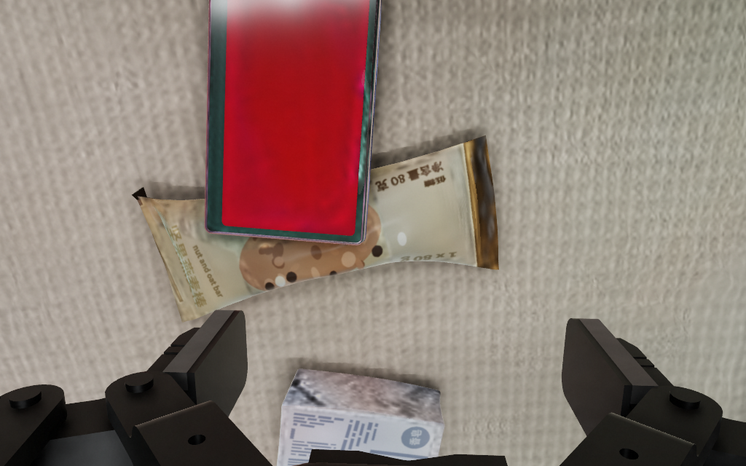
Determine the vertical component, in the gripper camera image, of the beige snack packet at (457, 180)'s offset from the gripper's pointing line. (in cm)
2 up
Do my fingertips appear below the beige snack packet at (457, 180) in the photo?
yes
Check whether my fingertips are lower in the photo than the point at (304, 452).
no
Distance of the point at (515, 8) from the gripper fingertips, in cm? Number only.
19
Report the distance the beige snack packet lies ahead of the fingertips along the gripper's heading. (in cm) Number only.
14
